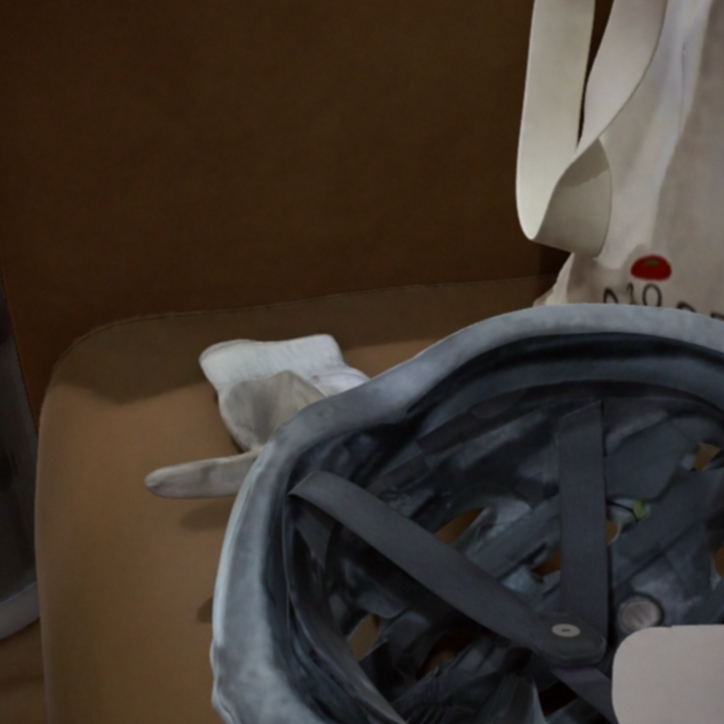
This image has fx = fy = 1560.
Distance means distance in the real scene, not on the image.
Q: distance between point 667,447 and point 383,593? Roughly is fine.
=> 12 cm
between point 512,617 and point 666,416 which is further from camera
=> point 666,416
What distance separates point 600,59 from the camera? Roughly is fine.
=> 65 cm
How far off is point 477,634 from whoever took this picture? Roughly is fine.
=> 61 cm
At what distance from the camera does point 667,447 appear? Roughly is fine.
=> 60 cm
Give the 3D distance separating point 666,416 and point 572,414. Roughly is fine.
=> 4 cm
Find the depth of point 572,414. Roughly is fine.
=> 59 cm
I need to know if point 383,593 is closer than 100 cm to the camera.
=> yes
